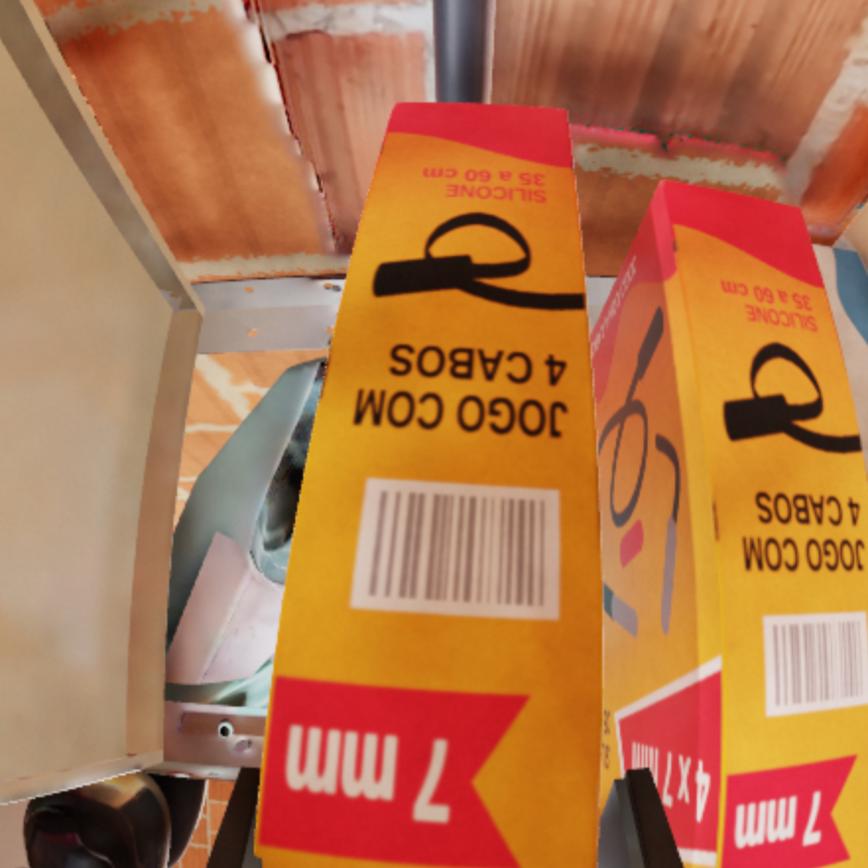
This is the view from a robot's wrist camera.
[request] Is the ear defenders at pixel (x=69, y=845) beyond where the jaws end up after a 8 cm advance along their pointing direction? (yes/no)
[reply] no
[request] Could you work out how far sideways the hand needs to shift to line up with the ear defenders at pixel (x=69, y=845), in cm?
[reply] 18.8 cm to the left, approximately.
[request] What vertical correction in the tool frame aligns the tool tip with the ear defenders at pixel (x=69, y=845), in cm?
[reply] You need 16.9 cm down.
